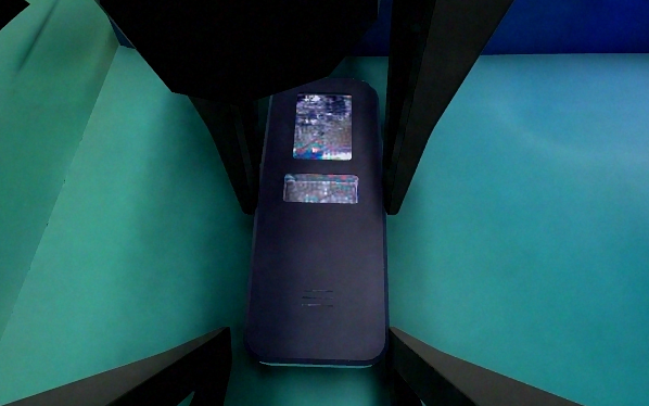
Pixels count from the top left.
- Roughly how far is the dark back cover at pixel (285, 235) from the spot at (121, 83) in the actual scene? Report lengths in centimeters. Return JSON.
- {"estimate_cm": 13.1}
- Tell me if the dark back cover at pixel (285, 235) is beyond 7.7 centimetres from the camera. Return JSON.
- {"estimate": true}
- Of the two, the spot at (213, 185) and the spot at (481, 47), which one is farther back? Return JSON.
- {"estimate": "spot at (213, 185)"}
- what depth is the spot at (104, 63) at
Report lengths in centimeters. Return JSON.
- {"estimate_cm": 21.0}
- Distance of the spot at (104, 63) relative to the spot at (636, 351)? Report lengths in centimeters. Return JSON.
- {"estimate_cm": 28.1}
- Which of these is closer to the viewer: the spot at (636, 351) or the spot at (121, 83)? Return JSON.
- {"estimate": "spot at (636, 351)"}
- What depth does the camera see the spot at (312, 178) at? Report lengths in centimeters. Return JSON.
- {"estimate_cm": 14.9}
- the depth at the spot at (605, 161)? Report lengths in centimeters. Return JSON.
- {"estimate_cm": 16.9}
